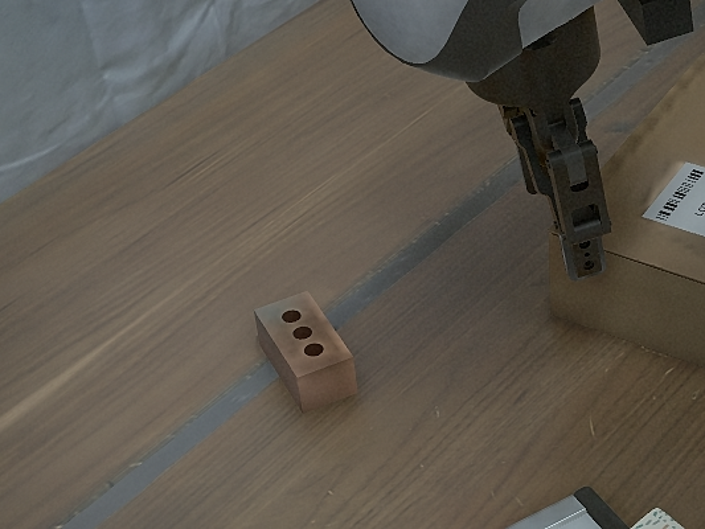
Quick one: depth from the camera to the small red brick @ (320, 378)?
37.6 inches
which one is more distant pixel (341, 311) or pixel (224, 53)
pixel (224, 53)
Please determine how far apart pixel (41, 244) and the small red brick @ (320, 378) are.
10.2 inches
